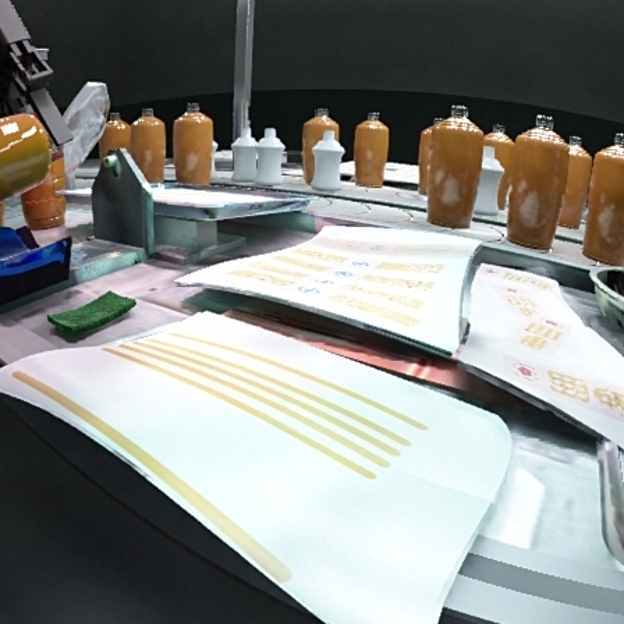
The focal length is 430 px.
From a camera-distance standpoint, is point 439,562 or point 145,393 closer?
point 439,562

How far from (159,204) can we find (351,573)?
455mm

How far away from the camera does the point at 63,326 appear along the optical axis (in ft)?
0.945

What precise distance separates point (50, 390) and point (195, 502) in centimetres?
11.0

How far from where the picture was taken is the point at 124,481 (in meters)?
0.178

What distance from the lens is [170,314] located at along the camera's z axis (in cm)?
34.3

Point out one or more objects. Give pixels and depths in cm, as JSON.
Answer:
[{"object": "gold stripe sheet", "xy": [315, 486], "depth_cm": 15.8}, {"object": "printed label sheet", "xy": [396, 282], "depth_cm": 40.7}, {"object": "white patterned sheet", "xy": [528, 315], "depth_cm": 35.2}]

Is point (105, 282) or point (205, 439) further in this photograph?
point (105, 282)

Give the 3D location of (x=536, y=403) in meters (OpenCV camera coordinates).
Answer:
(0.127, 0.051, 0.217)

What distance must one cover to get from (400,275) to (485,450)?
256 mm

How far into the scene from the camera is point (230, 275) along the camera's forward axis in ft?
1.220

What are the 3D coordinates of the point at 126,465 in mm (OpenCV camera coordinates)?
(-82, 68, 170)

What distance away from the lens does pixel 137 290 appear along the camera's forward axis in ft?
1.274

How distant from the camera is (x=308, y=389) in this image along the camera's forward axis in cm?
24.0

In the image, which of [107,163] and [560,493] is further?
[107,163]

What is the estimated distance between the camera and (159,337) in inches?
11.33

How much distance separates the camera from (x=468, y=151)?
1.908 ft

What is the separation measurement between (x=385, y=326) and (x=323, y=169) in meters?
0.670
